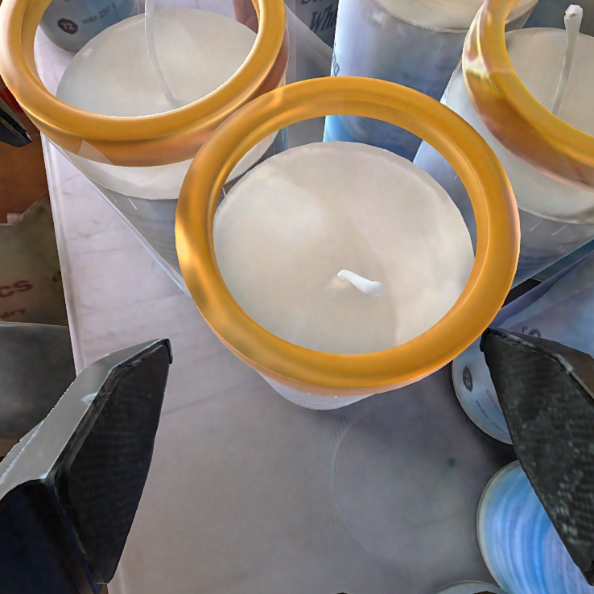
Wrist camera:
If I'm looking through this camera, how far away is the surface at (79, 431)? No need to be exact. Use a full sentence.
The distance from the camera to the surface at (79, 431) is 6cm.
Are the camera and the candle jar located at (295, 235) separated by more than 6cm?
yes
Can you tell me whether the surface at (51, 344) or the surface at (590, 378) is closer to the camera? Use a full sentence.
Weighing the surface at (51, 344) against the surface at (590, 378) for camera distance, the nearer is the surface at (590, 378).
What is the distance between the camera and the surface at (284, 346)? No need to be exact. Use a full sentence.
Looking through the camera, the surface at (284, 346) is about 8cm away.
Report the depth value at the surface at (197, 251). No need to be exact. Use a full sentence.
Looking through the camera, the surface at (197, 251) is about 8cm away.
How far is the surface at (197, 251) to the candle jar located at (295, 235)? No need to be exact. Use a full sentence.
The surface at (197, 251) and the candle jar located at (295, 235) sit about 3cm from each other.
For this image, determine the depth of the surface at (463, 123). No need to be exact. Use a full sentence.
In camera coordinates, the surface at (463, 123) has a depth of 9cm.
Say how far the surface at (284, 346) is from the surface at (79, 431). No need to be exact. Use a full sentence.
The real-world distance between the surface at (284, 346) and the surface at (79, 431) is approximately 3cm.
